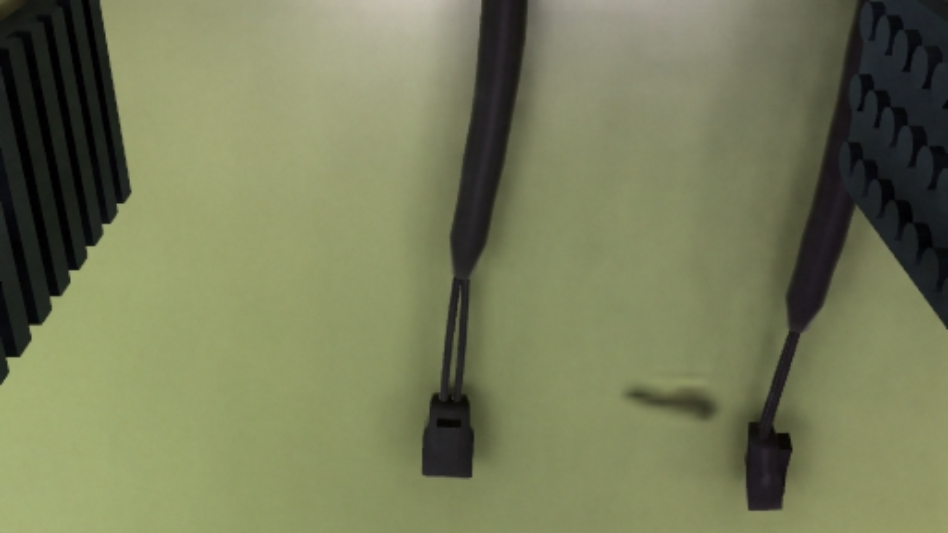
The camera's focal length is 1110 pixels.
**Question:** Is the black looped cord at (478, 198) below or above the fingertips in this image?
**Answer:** below

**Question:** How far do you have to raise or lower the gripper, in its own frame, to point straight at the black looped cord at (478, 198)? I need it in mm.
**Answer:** 38mm down

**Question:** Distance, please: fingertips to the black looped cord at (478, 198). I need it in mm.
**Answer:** ~65mm

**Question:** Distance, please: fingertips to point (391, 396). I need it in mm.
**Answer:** ~99mm

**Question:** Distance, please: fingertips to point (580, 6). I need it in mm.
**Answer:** ~62mm

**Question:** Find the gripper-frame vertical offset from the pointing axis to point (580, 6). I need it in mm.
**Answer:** 10mm down

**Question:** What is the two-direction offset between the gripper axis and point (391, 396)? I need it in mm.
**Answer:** 15mm left, 78mm down

